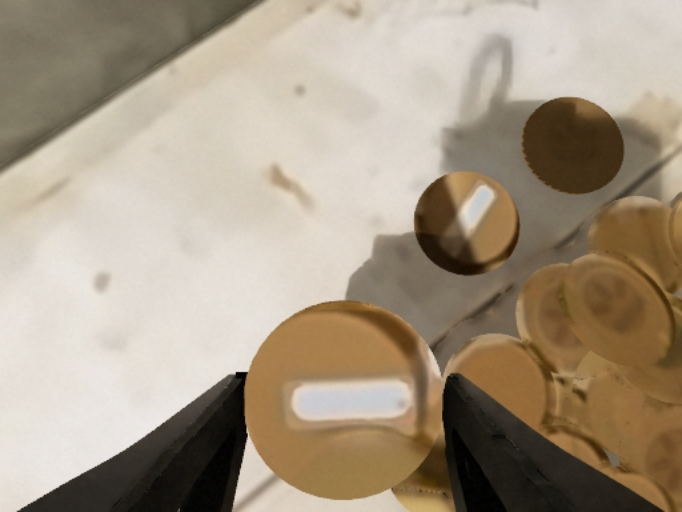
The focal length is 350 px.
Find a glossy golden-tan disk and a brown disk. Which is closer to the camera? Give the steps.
Glossy golden-tan disk: pixel (369, 376), depth ≈ 9.4 cm
Brown disk: pixel (577, 158), depth ≈ 18.5 cm
Depths: 9.4 < 18.5
Answer: glossy golden-tan disk
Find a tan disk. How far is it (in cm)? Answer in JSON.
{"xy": [616, 234], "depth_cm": 17.9}
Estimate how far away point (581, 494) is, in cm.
4.7
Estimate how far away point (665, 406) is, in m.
0.158
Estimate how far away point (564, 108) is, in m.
0.188
